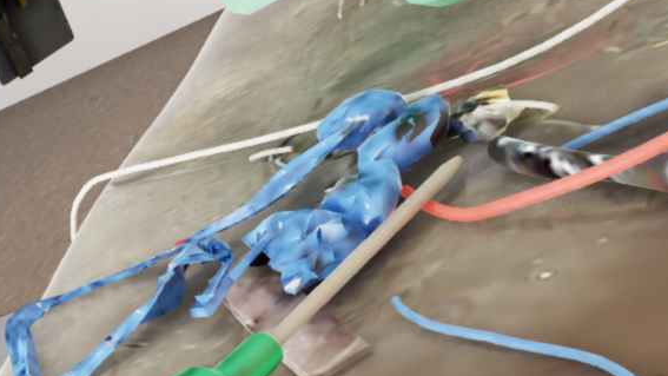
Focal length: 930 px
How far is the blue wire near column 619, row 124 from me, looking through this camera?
9.9 inches
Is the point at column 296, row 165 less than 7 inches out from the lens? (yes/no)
No
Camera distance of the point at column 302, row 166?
12.1 inches
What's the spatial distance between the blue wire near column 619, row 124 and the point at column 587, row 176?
1.5 inches
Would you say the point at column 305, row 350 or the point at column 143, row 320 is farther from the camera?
The point at column 143, row 320
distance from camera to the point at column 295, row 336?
9.5 inches
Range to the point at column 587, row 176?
8.7 inches
